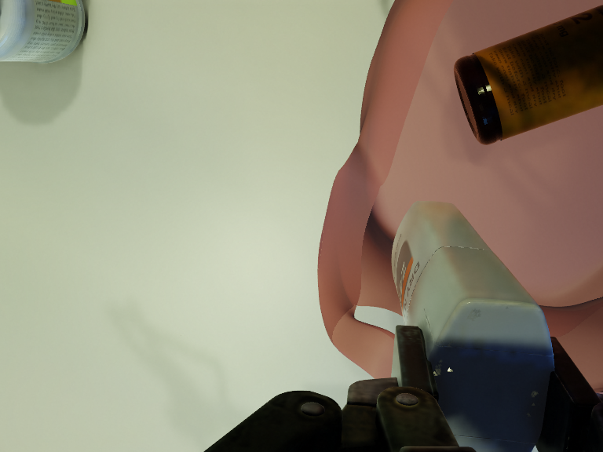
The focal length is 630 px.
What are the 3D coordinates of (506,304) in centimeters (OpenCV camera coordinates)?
(4.5, 1.7, 13.8)

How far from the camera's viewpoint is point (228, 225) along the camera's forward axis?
400 mm

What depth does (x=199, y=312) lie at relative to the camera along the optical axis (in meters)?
0.417

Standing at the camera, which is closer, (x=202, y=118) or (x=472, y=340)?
(x=472, y=340)

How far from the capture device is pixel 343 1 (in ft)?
1.177

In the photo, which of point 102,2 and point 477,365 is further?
point 102,2

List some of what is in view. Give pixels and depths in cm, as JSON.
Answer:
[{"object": "white container", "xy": [441, 227], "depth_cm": 20.4}, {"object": "dark bottle", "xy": [544, 60], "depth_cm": 30.7}]

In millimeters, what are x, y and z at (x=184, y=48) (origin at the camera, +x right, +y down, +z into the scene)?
(-68, -104, 376)

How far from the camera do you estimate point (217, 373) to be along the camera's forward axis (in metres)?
0.427

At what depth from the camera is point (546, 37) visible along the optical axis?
31.2 cm

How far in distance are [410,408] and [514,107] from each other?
0.234 meters

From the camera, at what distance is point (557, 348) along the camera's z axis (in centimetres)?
15.3

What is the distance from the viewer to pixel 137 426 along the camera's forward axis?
444mm

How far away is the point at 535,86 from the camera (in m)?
0.309

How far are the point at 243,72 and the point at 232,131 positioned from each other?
0.035 metres

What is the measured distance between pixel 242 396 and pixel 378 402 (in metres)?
0.324

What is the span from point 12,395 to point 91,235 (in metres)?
0.134
